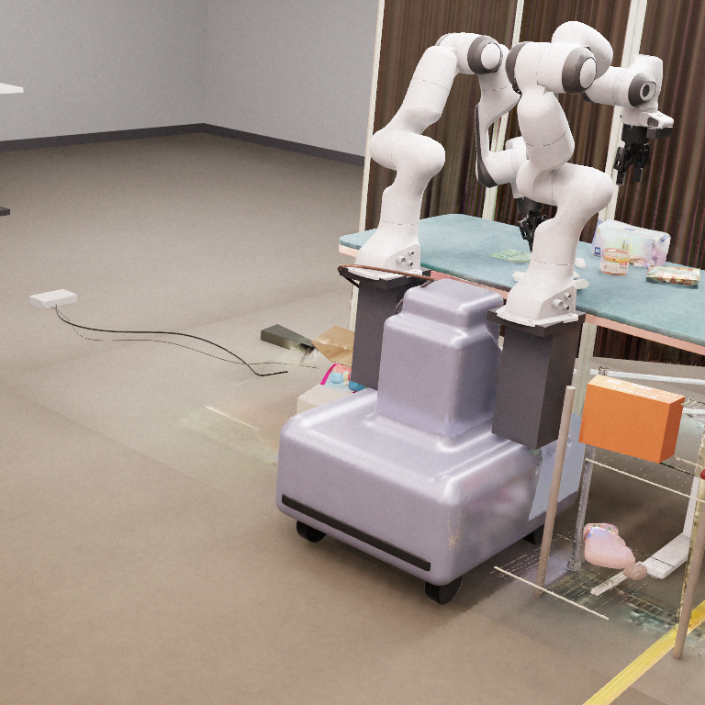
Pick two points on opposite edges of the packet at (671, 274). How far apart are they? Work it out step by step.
Physical size: about 15.5 cm
Edges: (646, 273), (700, 277)
Size in pixels = sqrt((700 - 646)^2 + (277 - 273)^2) = 54 px
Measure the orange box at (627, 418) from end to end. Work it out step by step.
Physical size: about 24.0 cm
Edges: (583, 407), (678, 431)
Size in pixels = sqrt((678 - 583)^2 + (431 - 407)^2) = 98 px
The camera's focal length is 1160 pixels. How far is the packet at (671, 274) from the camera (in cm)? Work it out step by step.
Depth = focal length * physical size / size in pixels = 1160 * 15.5 / 54 = 333.0 cm
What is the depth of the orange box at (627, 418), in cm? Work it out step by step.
Depth = focal length * physical size / size in pixels = 1160 * 24.0 / 98 = 284.1 cm
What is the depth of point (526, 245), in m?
3.80
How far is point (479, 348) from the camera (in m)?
3.06
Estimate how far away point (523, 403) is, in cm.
305.5
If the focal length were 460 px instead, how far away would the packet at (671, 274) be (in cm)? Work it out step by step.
Depth = focal length * physical size / size in pixels = 460 * 15.5 / 54 = 132.0 cm
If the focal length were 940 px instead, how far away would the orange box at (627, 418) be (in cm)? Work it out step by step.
Depth = focal length * physical size / size in pixels = 940 * 24.0 / 98 = 230.2 cm
